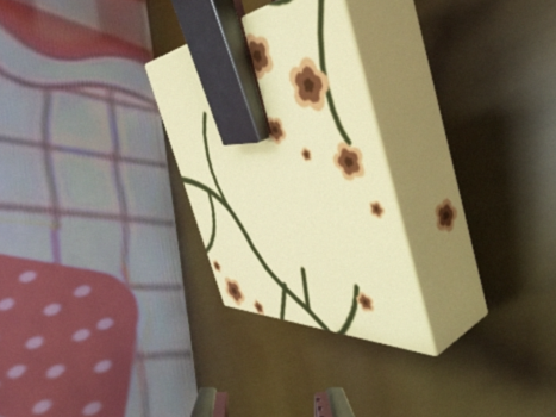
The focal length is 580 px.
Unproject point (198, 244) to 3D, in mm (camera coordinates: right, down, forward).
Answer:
(-47, 21, 341)

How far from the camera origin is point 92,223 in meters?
0.33

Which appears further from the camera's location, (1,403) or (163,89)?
(1,403)

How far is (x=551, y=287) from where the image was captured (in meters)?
0.19

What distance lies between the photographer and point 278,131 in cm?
17.1

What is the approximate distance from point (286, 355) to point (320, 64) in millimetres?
166

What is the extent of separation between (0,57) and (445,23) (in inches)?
9.39

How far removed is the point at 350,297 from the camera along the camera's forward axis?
17.4 cm

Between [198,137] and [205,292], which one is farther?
[205,292]

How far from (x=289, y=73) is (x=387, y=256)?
0.183 feet

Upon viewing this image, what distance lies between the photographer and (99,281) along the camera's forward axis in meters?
0.32

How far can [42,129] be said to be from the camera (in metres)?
0.32

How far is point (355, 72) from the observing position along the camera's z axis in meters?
0.14

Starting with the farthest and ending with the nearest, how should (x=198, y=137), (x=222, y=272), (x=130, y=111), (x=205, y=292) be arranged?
(x=130, y=111)
(x=205, y=292)
(x=222, y=272)
(x=198, y=137)

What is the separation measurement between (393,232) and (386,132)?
26mm

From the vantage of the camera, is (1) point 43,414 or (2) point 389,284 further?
(1) point 43,414

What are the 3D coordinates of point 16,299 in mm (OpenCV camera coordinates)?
(-128, 45, 281)

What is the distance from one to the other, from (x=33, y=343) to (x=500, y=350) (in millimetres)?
209

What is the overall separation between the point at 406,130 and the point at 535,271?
76 millimetres

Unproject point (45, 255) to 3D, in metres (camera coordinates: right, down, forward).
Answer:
(-0.120, 0.024, 0.299)

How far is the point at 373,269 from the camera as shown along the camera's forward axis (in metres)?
0.16

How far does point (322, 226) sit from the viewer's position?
0.17m

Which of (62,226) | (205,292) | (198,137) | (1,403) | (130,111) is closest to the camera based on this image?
(198,137)
